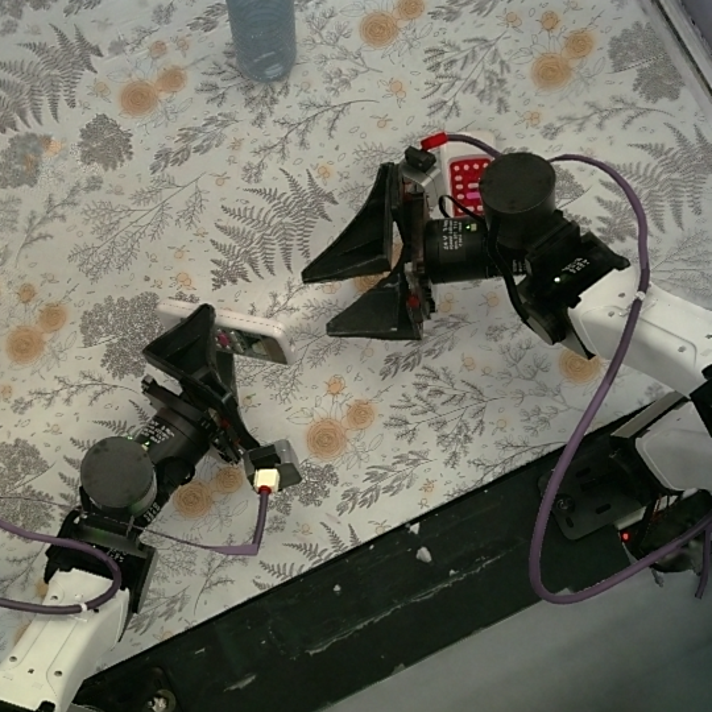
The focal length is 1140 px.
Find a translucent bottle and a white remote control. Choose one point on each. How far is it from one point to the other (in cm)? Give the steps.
Translucent bottle: pixel (255, 45), depth ≈ 110.5 cm
White remote control: pixel (243, 339), depth ≈ 103.1 cm
Offset across the image ≈ 28.7 cm
Depth offset = 110.5 - 103.1 = 7.4 cm
Straight-line distance = √(offset across the image² + depth offset²) = √(28.7² + 7.4²) = 29.6 cm
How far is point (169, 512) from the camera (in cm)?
115.2
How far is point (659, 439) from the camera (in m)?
0.930
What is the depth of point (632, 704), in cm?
108.8
